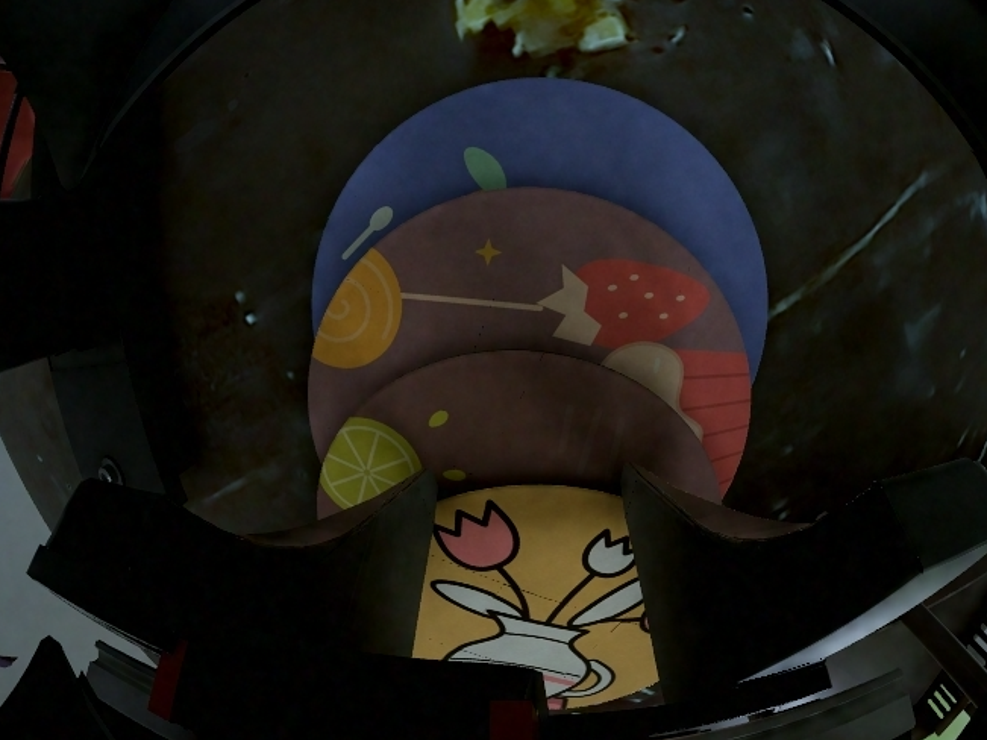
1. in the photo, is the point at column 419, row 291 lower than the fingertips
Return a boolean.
False
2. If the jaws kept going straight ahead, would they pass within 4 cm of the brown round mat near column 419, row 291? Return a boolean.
False
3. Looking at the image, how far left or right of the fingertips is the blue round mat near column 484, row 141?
1.2 cm to the left
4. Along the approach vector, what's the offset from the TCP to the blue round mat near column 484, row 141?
5.7 cm
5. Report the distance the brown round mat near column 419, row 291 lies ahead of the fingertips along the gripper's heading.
3.3 cm
